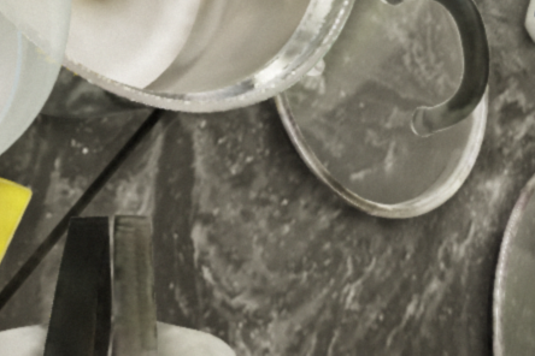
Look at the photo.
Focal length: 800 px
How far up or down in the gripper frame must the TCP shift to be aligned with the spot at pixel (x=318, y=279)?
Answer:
Roughly 17.6 centimeters down.
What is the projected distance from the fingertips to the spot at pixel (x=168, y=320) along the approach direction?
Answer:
14.3 centimeters.
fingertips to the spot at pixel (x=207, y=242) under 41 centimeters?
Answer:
yep
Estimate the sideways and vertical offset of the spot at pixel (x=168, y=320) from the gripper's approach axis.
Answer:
Move 1.5 centimeters right and 15.8 centimeters down.
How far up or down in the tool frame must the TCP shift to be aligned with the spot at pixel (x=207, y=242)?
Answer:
It's 13.9 centimeters down.
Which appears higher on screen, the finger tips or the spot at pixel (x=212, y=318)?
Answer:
In the image, the finger tips appear higher than the spot at pixel (x=212, y=318).
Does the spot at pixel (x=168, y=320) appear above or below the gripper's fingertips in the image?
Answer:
The spot at pixel (x=168, y=320) appears below the gripper's fingertips in the image.
